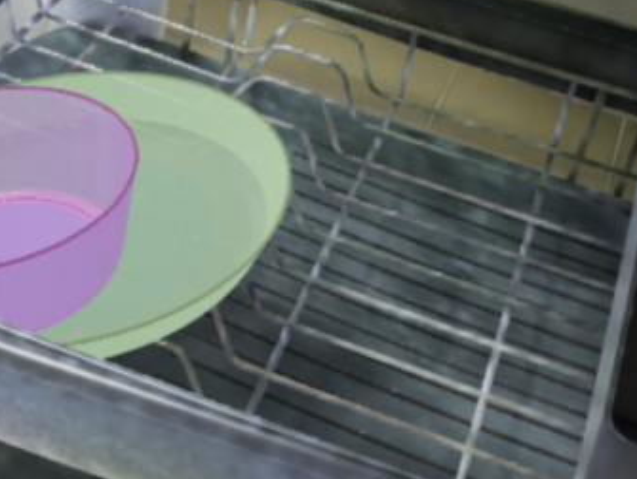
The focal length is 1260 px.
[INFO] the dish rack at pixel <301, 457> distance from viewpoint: 0.402 metres
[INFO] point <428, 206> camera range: 0.682 metres
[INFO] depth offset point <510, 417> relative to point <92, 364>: 0.173 metres
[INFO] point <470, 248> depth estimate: 0.666 metres
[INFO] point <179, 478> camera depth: 0.429 metres
